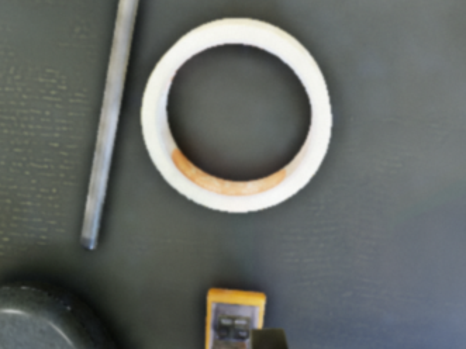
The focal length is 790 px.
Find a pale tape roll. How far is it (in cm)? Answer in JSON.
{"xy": [206, 186], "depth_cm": 41.1}
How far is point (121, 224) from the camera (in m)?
0.44
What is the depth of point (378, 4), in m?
0.39
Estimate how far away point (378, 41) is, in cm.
39.9
